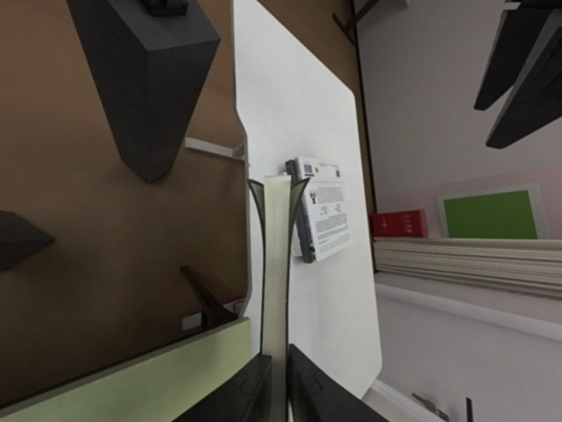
Which lies at the greater depth: pixel (95,398) or the white book at (315,197)? -> white book at (315,197)
What depth would a depth sensor at the camera report for the dark grey book at (275,321)? Report lengths in cm. Leave out the unit. -> 8.5
Tell me how far into the scene pixel (500,325) sits, measured from the camera. Report lengths in cm. Leave out the unit. -> 109.5
Could you check if pixel (57,375) is closer to the camera than 30 cm? Write 1 for yes and 0 for no. -> 0
please estimate depth for pixel (228,224)
Report lengths in cm. Leave out the unit. -> 103.9
